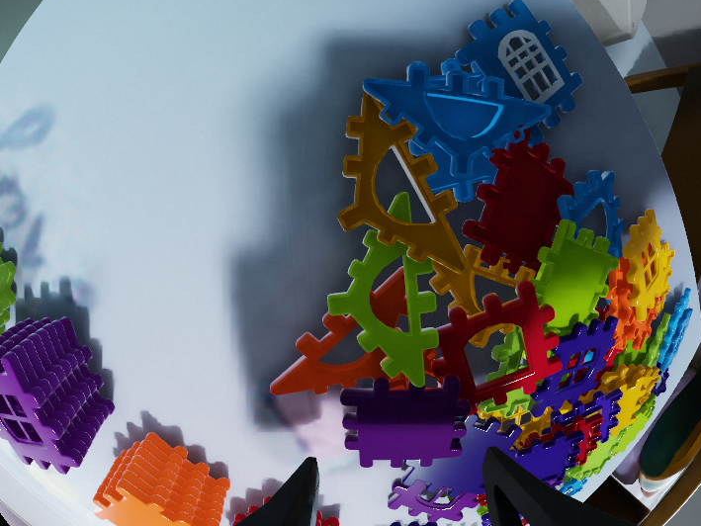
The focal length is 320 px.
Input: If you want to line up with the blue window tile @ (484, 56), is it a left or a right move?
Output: right
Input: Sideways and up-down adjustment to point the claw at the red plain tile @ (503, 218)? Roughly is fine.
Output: 4 cm right, 9 cm up
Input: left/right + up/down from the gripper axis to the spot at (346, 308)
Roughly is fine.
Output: 2 cm left, 6 cm up
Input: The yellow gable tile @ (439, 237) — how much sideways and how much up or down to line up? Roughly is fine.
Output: 1 cm right, 8 cm up
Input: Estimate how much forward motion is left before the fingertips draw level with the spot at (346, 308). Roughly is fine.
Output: roughly 2 cm
